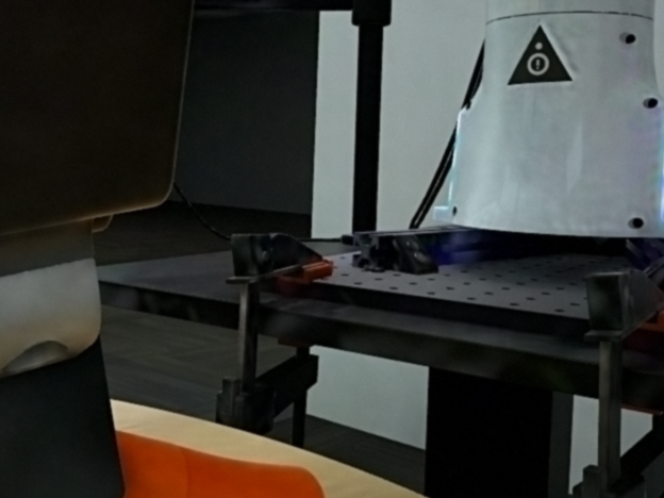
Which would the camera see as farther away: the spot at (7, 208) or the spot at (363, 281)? The spot at (363, 281).
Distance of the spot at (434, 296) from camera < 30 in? Yep.
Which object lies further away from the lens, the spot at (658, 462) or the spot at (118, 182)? The spot at (658, 462).
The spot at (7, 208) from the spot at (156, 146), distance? 0.6 in.
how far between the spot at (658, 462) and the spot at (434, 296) 5.7 in.
